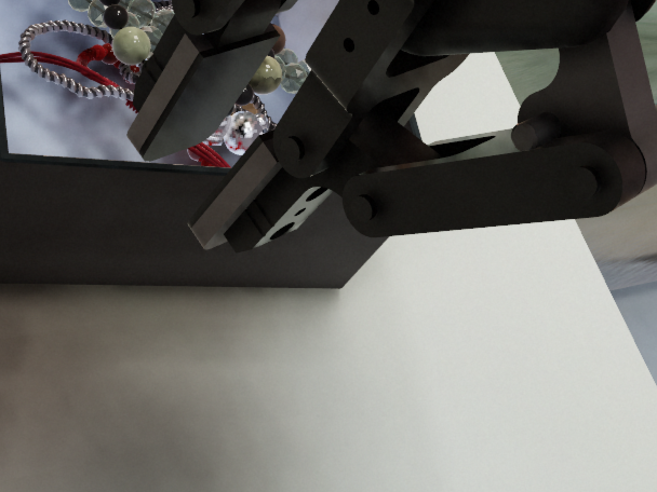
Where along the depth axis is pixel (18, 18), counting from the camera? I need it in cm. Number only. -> 35.9
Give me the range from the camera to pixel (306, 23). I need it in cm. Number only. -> 38.8
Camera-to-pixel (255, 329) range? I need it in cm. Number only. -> 34.6
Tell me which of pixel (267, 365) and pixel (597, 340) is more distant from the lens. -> pixel (597, 340)
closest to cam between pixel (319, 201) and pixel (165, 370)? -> pixel (319, 201)
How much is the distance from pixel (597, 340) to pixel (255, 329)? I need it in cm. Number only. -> 12.5
